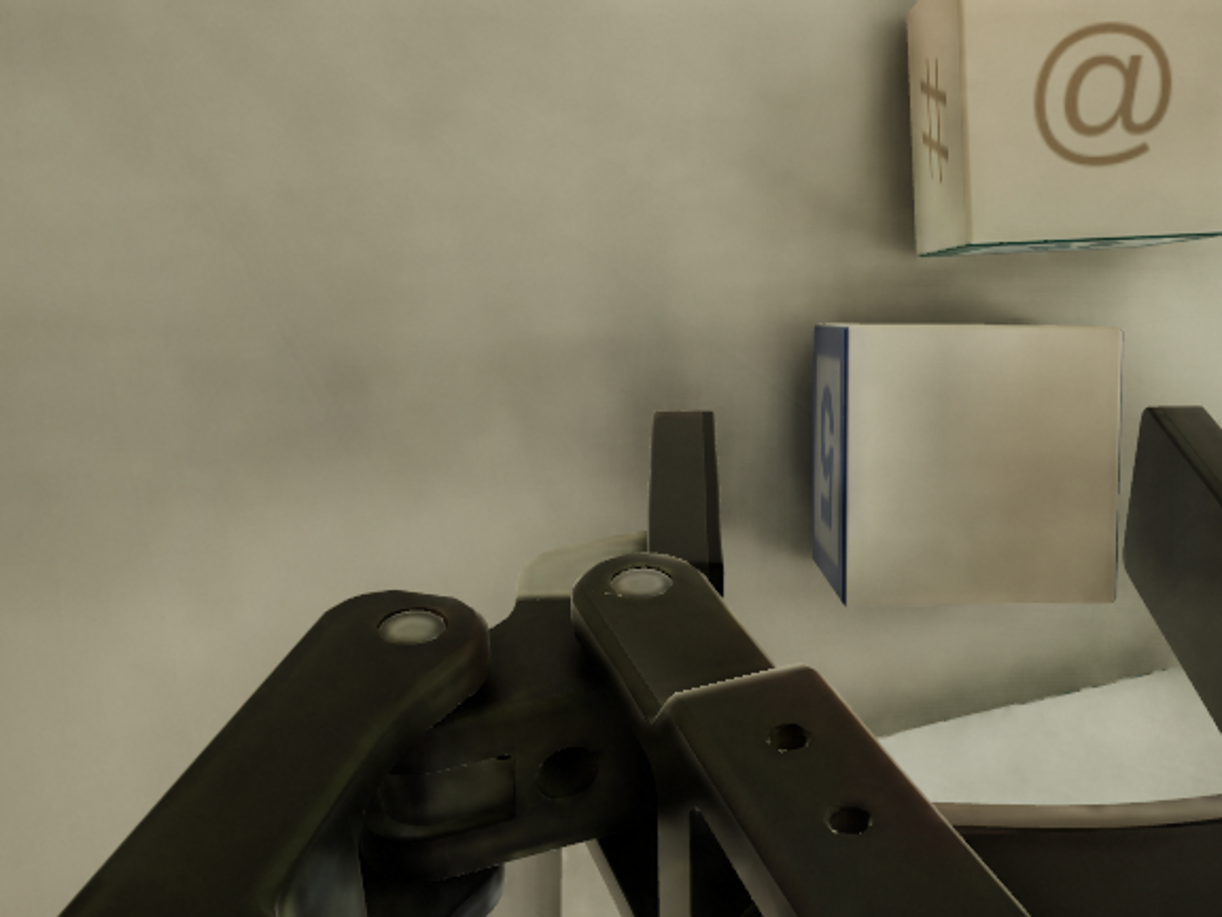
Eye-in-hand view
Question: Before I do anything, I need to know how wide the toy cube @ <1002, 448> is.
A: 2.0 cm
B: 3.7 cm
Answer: B

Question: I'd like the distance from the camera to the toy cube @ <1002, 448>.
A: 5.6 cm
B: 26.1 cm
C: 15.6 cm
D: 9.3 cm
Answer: C

